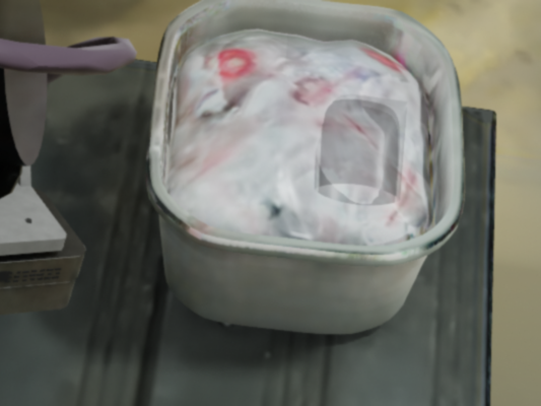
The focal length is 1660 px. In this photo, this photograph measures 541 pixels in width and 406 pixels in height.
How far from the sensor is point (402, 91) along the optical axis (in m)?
0.786

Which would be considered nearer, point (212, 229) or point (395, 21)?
point (212, 229)

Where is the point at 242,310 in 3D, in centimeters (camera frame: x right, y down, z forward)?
(-1.3, 4.9, 76.4)

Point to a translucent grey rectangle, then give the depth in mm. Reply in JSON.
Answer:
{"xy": [361, 131], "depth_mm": 744}

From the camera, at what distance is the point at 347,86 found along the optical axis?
76.9 centimetres

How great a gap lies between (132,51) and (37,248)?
4.36 inches

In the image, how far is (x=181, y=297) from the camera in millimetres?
778

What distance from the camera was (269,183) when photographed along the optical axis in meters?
0.732

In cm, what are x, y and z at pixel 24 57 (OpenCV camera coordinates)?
(-5.8, -3.4, 39.3)

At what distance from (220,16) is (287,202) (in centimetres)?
11.3

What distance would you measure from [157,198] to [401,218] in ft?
0.354

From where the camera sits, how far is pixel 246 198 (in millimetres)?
730

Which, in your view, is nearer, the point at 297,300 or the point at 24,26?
the point at 24,26

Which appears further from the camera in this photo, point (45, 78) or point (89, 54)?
point (45, 78)

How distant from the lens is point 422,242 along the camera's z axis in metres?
0.715

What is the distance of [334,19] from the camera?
79.9 centimetres

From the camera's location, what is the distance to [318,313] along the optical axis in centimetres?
76.2

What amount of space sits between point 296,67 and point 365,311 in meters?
0.118
